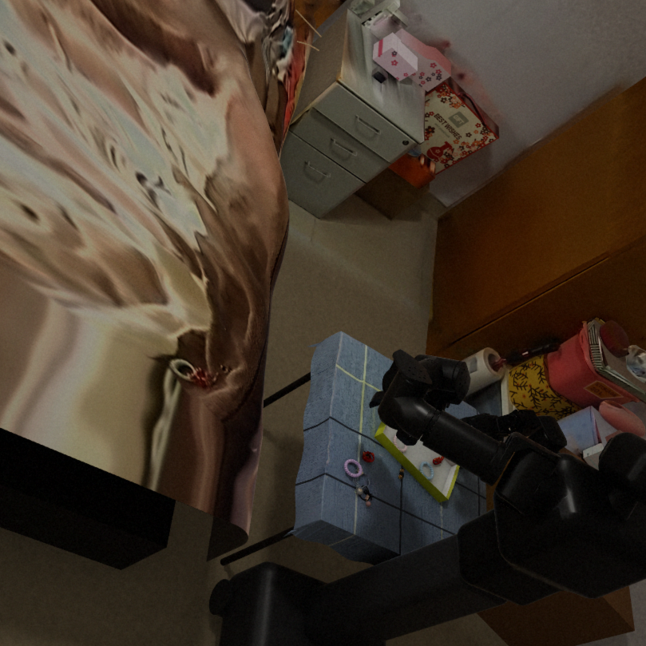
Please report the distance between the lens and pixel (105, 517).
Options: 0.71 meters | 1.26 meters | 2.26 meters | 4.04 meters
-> 2.26 meters
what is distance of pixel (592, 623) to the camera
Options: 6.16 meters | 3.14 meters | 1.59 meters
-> 3.14 meters
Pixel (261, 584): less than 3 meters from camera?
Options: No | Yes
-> Yes
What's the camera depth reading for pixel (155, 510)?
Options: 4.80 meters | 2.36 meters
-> 2.36 meters
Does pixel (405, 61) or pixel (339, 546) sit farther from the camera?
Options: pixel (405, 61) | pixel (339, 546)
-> pixel (405, 61)
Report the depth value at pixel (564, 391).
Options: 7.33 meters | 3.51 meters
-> 3.51 meters
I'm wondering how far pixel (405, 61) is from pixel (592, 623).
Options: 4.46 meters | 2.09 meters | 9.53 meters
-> 2.09 meters
